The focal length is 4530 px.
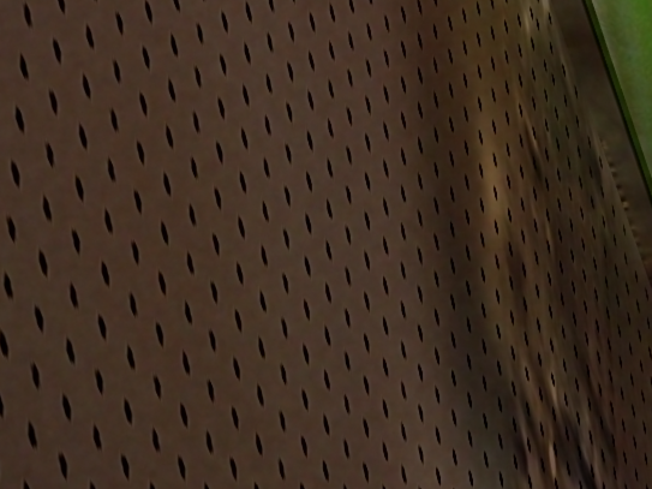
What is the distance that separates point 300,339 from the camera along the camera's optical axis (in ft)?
3.620

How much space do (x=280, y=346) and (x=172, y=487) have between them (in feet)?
0.422

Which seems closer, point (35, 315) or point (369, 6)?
point (35, 315)

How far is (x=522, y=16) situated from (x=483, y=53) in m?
0.095

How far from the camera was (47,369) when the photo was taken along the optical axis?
0.882 m

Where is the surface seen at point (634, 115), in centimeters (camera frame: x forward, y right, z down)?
(183.7, 12.5, -5.2)

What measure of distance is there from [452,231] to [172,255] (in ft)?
1.112

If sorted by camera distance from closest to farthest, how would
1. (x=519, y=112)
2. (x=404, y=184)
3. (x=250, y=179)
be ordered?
(x=250, y=179), (x=404, y=184), (x=519, y=112)

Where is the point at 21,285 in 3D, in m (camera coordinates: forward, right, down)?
(0.875, -0.059, 0.008)

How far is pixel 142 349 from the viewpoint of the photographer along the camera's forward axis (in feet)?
3.132

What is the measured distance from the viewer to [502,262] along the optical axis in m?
1.399

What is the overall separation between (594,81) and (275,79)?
0.506 m

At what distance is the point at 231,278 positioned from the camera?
1.045m

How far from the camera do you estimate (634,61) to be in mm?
1822

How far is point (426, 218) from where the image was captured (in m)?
1.293

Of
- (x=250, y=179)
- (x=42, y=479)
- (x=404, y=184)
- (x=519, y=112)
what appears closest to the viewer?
(x=42, y=479)

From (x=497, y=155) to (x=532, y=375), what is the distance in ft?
0.235

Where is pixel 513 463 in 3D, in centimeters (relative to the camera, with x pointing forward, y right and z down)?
(135.0, 5.6, 6.5)

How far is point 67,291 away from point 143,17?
122 mm

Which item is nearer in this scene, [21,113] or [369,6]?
[21,113]

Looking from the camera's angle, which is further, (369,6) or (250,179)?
(369,6)

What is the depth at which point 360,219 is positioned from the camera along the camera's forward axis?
1.202 metres

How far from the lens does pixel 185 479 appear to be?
0.969 metres
